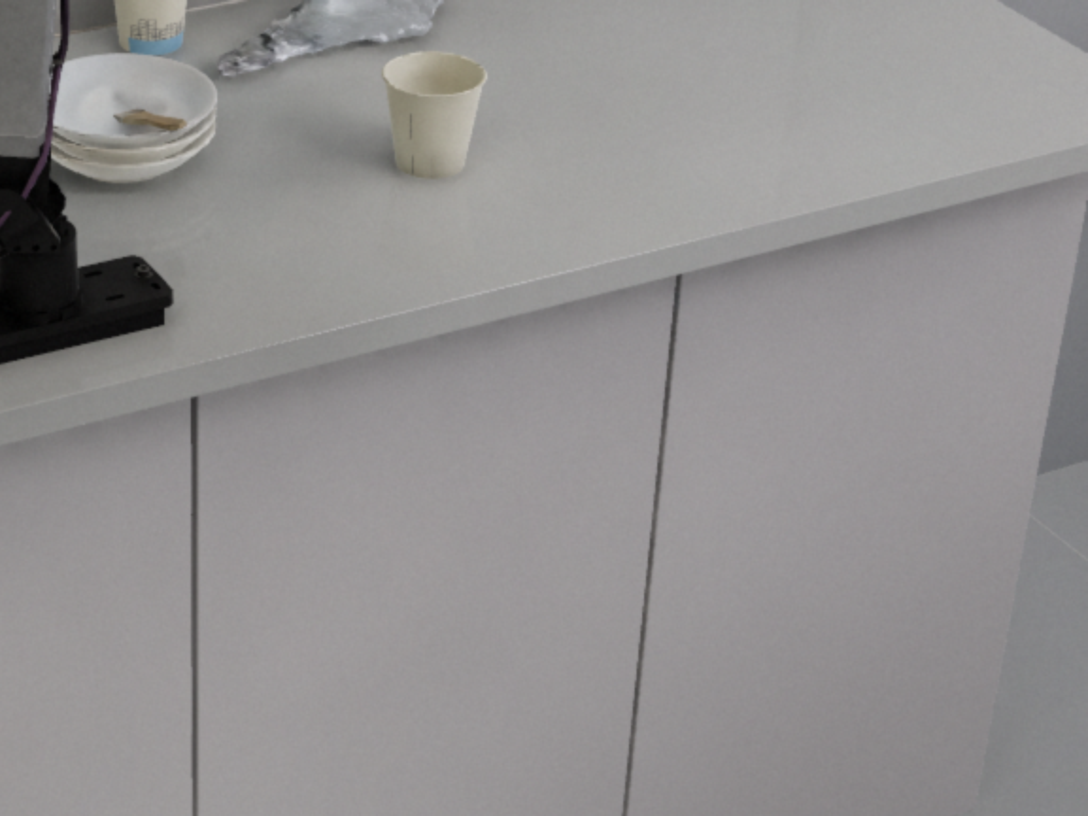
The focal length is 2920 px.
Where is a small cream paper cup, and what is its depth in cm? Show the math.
Location: (425, 87)
Edges: (430, 51), (450, 175)
Apparent size = √((450 − 430)² + (175 − 51)²) = 126 px
Real size ≈ 10.7 cm
Distance from the camera = focal length × real size / apparent size = 2920 × 10.7 / 126 = 248.0 cm
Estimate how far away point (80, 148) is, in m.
2.360
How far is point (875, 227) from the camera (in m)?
2.584
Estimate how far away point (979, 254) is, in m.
2.667
